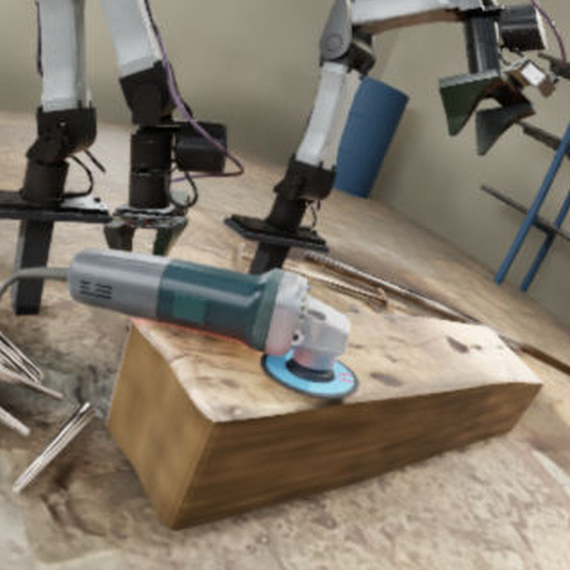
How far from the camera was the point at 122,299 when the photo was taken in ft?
1.635

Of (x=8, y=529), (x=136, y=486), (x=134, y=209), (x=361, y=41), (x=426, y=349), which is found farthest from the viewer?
(x=361, y=41)

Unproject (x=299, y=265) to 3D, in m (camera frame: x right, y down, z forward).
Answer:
(0.042, -0.058, 1.525)

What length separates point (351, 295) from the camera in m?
1.437

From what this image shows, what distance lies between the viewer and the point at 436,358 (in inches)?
29.74

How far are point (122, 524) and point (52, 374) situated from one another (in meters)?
0.267

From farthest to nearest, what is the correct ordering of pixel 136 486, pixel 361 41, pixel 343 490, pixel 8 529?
pixel 361 41 → pixel 343 490 → pixel 136 486 → pixel 8 529

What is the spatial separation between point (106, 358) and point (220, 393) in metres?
0.326

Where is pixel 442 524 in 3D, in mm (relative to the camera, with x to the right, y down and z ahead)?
(228, 313, 637)

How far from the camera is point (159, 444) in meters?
0.475

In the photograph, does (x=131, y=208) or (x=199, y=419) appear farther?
(x=131, y=208)

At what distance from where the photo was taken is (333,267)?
1.592 metres

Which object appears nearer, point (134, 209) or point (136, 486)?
point (136, 486)

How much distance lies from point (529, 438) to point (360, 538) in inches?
27.01

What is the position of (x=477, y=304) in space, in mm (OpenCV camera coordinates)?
(834, 48, 2154)

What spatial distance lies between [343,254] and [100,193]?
87.3cm

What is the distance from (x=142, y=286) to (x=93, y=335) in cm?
31.7

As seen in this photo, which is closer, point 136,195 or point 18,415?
point 18,415

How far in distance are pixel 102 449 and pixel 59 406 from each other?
89mm

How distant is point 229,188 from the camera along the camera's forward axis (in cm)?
228.6

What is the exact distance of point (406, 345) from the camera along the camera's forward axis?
29.29 inches

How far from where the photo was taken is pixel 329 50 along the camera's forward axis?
0.868 m

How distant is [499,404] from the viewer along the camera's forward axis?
0.873 metres
